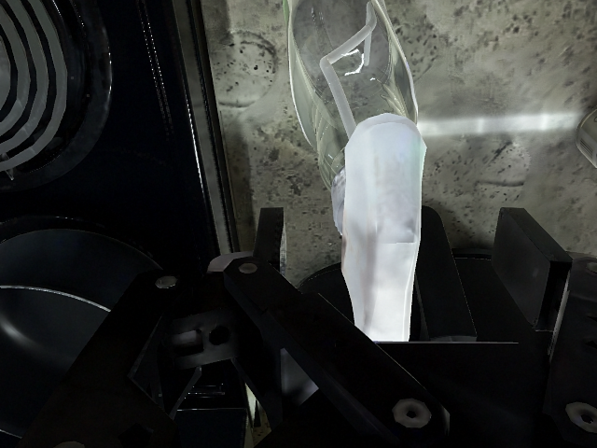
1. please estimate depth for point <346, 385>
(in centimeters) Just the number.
8
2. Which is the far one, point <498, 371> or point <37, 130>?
point <37, 130>
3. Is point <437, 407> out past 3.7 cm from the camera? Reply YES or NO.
YES.
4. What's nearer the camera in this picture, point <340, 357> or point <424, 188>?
point <340, 357>
